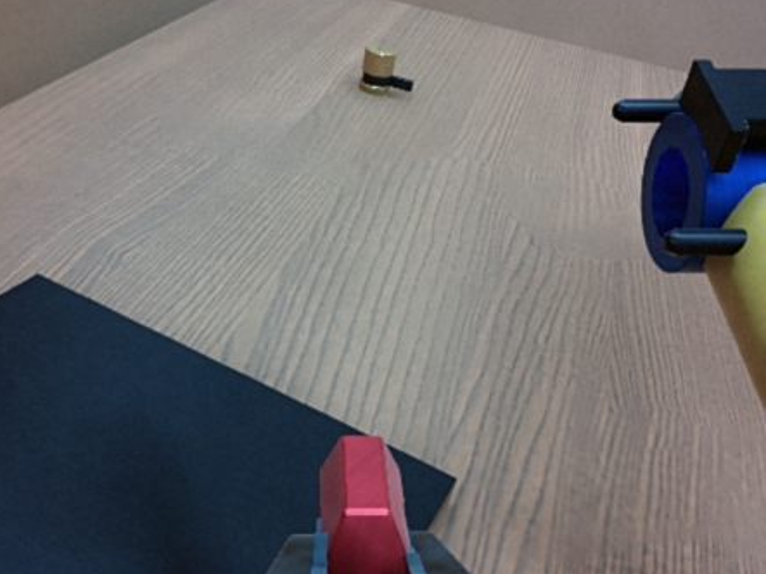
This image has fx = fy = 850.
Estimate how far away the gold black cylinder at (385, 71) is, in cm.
73.9
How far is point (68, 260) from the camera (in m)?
0.466
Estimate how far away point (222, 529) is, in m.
0.312
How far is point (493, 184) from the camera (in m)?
0.637
